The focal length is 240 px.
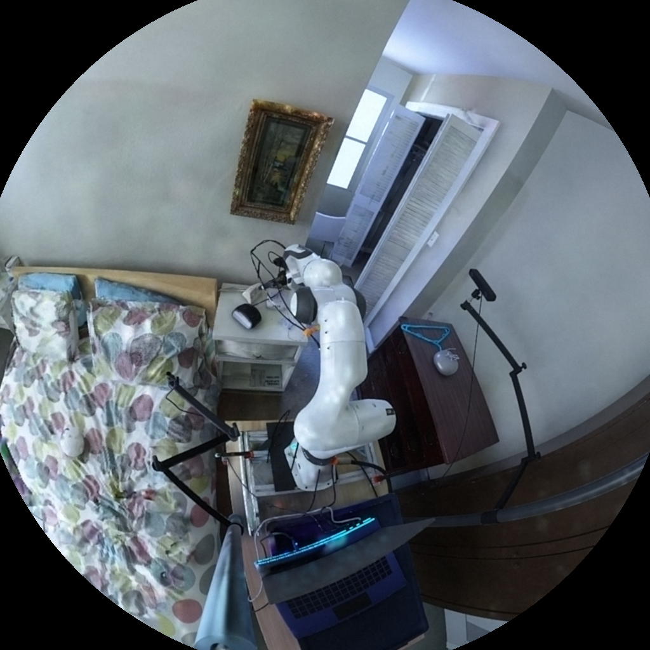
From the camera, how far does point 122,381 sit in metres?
0.913

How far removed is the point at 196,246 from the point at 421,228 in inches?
59.23

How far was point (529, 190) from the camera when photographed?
2.928 ft

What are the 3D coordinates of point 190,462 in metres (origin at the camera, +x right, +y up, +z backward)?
(-0.620, -0.634, -0.864)

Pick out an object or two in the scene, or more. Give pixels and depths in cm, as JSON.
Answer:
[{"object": "dresser drawer", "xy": [396, 388], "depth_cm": 134.3}, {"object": "laptop", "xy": [338, 587], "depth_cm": 34.7}, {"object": "nightstand drawer", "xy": [270, 350], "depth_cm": 118.7}]

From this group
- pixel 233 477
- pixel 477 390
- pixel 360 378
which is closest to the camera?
pixel 360 378

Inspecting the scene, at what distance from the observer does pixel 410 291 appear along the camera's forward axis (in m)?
1.709

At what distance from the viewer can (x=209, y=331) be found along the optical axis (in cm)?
122.8

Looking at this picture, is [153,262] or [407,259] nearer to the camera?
[153,262]

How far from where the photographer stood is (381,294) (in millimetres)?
2104

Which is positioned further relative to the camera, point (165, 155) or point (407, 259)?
point (407, 259)

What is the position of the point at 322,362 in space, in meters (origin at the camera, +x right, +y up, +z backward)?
(-0.007, -0.087, -0.552)

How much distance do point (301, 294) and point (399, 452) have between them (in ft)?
3.668

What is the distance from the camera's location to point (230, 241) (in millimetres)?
1091

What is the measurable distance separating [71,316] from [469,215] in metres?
2.360

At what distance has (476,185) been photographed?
42.63 inches

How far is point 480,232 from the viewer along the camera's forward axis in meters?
1.214

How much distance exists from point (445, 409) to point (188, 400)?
1098 mm
